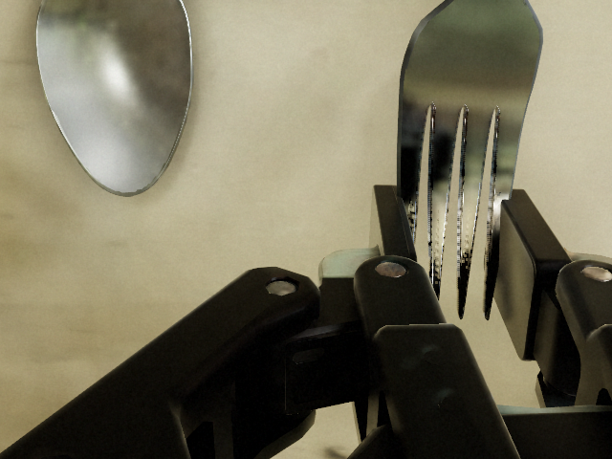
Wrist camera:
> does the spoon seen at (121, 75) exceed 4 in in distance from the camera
yes
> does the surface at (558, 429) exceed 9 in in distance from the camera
no
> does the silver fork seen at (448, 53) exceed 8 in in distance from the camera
no
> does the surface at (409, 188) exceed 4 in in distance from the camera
yes
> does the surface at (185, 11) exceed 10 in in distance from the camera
no
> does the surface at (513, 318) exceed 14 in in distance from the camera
no
